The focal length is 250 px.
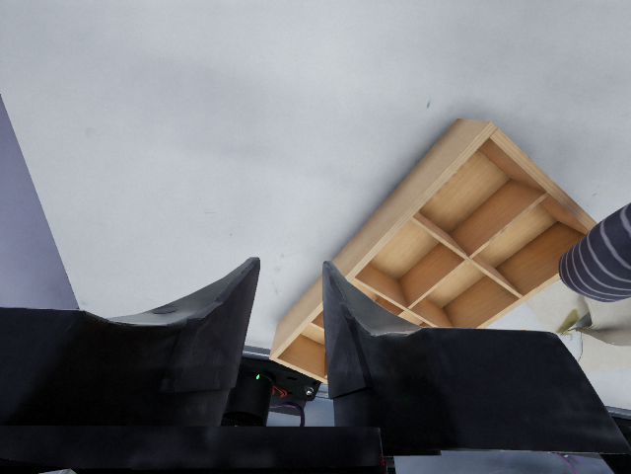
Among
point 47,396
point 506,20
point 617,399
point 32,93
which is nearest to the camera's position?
point 47,396

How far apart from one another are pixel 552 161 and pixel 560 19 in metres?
0.105

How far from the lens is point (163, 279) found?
307 millimetres

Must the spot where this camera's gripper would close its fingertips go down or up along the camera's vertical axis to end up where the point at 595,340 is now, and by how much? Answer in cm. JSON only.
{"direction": "down", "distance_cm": 12.5}

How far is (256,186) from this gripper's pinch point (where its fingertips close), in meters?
0.124

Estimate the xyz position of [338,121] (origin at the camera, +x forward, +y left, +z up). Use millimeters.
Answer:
(209, -20, 98)

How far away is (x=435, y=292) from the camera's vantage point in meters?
0.293

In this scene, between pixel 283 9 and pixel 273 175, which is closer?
pixel 283 9

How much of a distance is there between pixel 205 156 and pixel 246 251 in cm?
10.7

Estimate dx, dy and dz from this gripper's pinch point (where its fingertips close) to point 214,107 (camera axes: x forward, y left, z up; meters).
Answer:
(0.066, 0.071, 0.121)

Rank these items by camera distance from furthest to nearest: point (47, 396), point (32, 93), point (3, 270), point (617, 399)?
point (617, 399) > point (3, 270) > point (32, 93) > point (47, 396)

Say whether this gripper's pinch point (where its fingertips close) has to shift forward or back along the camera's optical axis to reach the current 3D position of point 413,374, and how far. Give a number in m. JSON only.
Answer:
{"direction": "back", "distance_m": 0.104}

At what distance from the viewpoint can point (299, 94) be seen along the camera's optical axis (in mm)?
200

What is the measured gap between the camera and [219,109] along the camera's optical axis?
20.8cm

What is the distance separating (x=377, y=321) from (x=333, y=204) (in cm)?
18.6

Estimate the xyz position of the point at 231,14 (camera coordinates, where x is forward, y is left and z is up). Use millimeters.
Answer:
(177, 61, 160)

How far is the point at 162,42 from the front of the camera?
7.37 inches

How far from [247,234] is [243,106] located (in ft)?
0.409

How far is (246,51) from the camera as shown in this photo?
0.188m

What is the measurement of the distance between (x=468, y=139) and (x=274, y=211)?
0.577 ft

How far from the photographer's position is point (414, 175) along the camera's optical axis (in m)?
0.216

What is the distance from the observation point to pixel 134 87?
20.3cm

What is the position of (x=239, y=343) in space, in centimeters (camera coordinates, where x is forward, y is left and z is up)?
(11.1, 3.4, -4.8)

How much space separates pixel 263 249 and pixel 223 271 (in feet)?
0.203

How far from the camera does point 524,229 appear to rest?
247 mm

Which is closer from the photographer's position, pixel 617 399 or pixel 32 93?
pixel 32 93

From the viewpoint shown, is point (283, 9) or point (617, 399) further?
point (617, 399)
